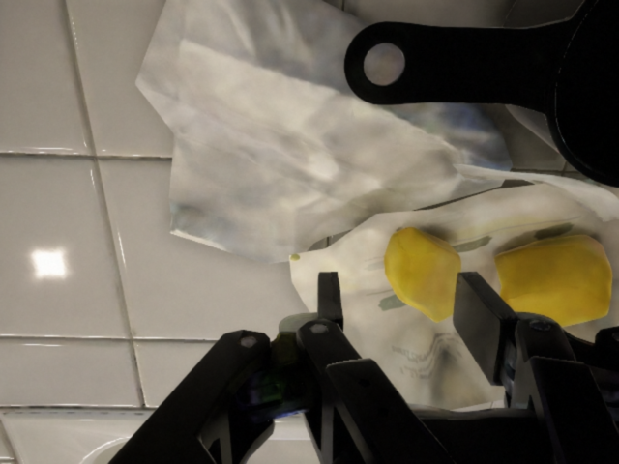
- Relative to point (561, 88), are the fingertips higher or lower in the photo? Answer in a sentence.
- In the photo, the fingertips appear lower than point (561, 88).
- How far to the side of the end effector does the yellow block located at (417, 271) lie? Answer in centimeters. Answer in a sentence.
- The lateral offset of the yellow block located at (417, 271) from the gripper fingertips is 1.8 cm right.
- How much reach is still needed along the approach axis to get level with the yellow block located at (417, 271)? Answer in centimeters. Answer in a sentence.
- Moving straight along its axis, the tool tip reaches the level of the yellow block located at (417, 271) after 3.9 cm.
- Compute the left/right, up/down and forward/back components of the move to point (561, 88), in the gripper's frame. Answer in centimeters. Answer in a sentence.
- It's 7.7 cm right, 7.1 cm up and 5.2 cm forward in the gripper's frame.
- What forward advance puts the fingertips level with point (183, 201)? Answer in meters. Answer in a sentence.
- Only counting the approach direction, point (183, 201) is forward of the fingertip plane by 0.062 m.
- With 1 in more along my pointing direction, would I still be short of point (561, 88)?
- yes
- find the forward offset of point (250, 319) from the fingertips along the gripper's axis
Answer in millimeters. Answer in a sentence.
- Along where the gripper points, the separation between its tips and point (250, 319) is 78 mm.
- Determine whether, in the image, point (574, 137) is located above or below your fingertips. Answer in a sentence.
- In the image, point (574, 137) is above the fingertips.
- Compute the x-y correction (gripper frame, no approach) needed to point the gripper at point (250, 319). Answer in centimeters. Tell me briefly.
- Shift 6.4 cm left and 5.4 cm down.
